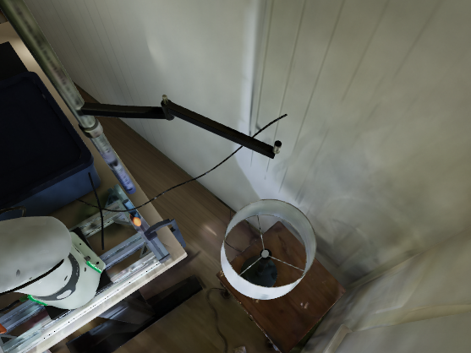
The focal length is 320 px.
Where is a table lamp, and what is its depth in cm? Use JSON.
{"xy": [254, 282], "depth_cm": 128.4}
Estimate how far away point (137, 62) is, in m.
1.39
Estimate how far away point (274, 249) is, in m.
1.39
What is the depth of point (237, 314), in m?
1.75
